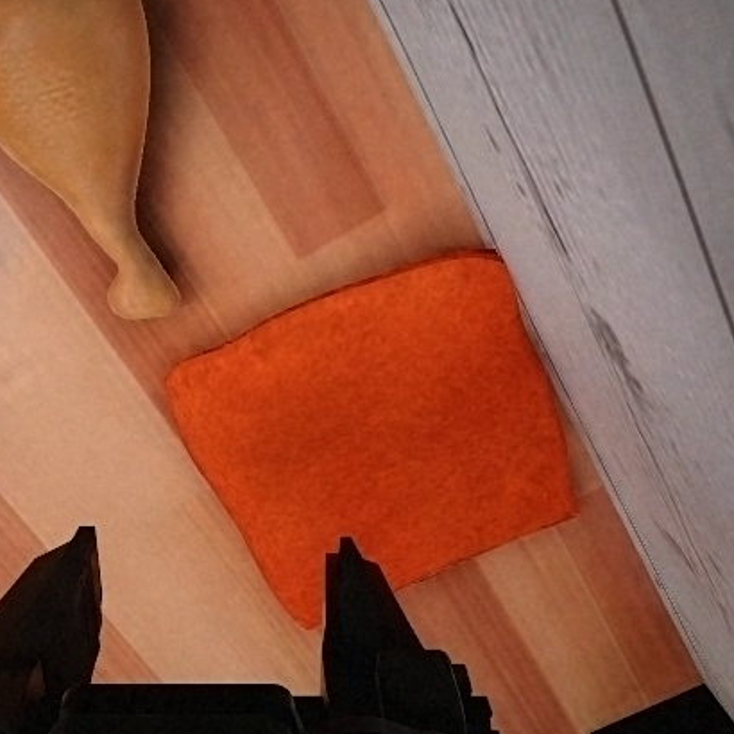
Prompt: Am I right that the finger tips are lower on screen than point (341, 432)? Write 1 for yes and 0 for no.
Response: 1

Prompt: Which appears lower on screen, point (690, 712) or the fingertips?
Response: point (690, 712)

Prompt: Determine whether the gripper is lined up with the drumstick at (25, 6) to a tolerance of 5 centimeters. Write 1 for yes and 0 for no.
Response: 0

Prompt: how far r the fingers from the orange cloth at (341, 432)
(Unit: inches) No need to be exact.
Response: 3 inches

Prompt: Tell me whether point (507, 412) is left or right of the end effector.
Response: right

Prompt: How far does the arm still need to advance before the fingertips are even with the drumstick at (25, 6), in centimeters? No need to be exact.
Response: 4 centimeters

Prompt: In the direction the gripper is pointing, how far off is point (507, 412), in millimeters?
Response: 64 millimeters

